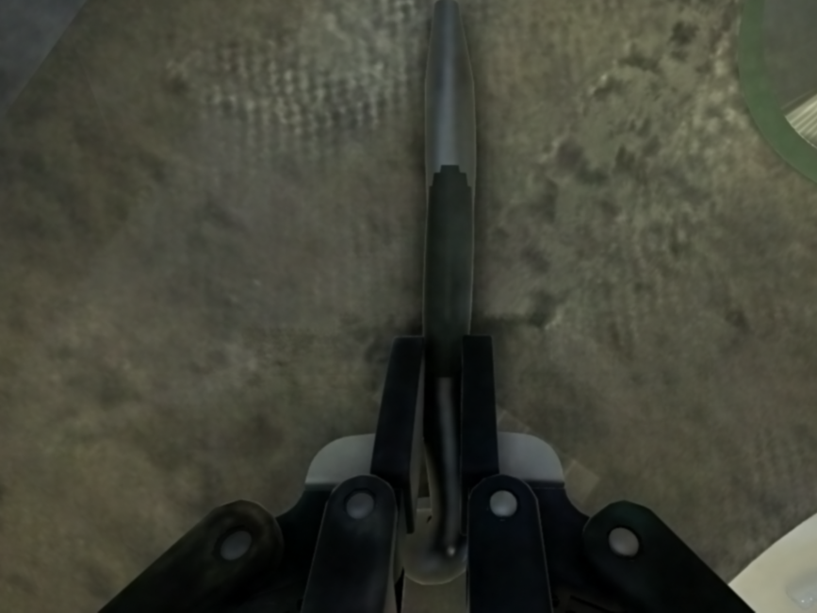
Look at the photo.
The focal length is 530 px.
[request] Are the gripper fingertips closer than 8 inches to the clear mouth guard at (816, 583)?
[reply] no
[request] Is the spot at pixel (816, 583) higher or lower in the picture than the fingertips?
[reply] lower
